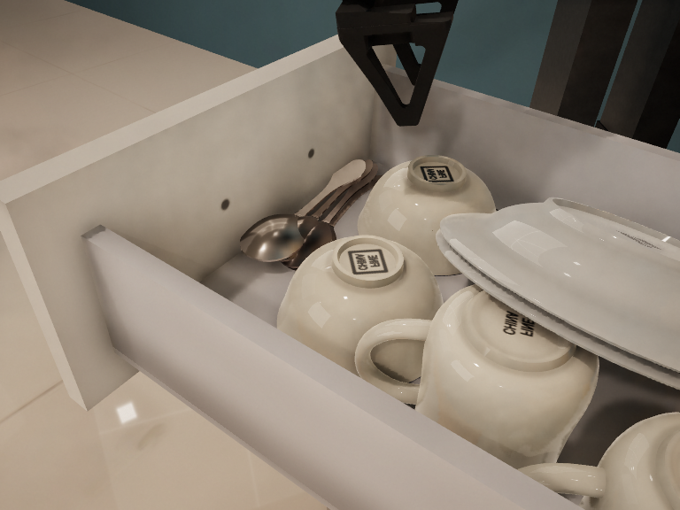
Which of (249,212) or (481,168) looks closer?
(249,212)

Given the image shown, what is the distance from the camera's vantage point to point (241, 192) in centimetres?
43.1

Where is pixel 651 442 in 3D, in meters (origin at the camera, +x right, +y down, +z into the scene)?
(0.127, 0.077, 0.239)

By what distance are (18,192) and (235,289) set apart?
0.170m

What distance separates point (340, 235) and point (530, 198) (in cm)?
16.4

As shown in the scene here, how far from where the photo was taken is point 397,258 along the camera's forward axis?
372 mm

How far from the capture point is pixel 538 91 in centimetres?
67.7

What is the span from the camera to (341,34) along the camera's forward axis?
35.0 cm

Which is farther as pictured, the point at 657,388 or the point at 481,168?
the point at 481,168

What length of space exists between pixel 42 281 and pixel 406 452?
217mm

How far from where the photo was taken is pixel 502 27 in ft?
5.533

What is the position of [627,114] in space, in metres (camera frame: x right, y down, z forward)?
(0.326, -0.159, 0.662)

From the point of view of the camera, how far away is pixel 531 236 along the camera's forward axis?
31.4 cm

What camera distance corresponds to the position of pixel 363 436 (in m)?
0.253

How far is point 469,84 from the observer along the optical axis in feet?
6.018

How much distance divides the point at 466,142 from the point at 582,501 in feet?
1.021

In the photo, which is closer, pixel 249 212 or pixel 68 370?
pixel 68 370

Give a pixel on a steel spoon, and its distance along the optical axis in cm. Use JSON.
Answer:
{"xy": [319, 231], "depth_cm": 46.1}

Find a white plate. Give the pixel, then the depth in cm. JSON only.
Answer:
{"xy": [606, 294], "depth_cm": 27.8}
